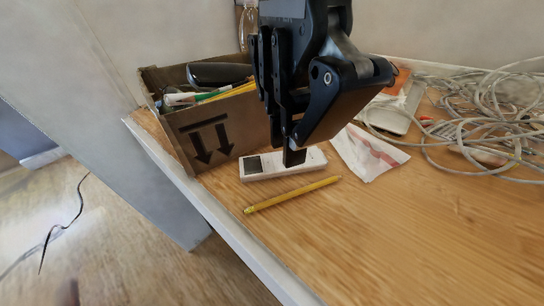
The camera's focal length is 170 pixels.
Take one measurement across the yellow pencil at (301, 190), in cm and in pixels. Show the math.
Physical span ≈ 14.5 cm
Edges: (243, 212), (341, 175)
Apparent span = √((341 - 243)² + (212 - 175)²) = 105 px
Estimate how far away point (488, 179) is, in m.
0.23
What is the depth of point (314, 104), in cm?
8.1
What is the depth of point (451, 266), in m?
0.16
